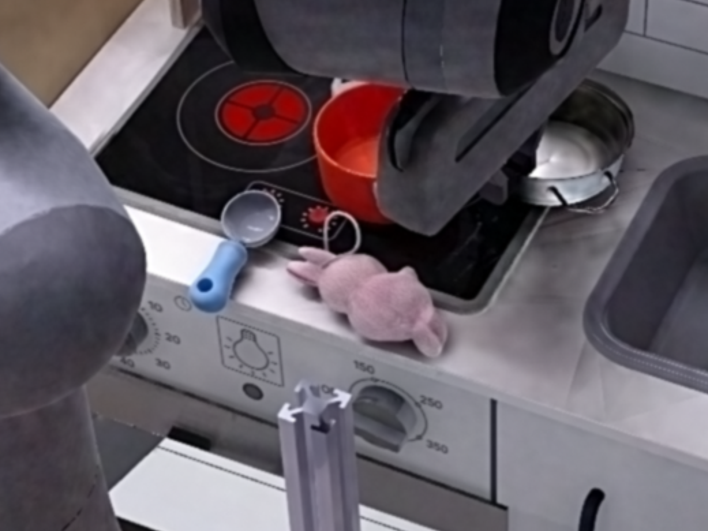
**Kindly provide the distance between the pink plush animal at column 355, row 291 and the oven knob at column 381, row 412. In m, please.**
0.08 meters.

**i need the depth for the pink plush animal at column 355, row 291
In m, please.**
1.25 meters.

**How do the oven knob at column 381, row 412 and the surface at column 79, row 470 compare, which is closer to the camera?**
The surface at column 79, row 470.

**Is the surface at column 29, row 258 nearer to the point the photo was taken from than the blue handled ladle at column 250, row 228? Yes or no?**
Yes.

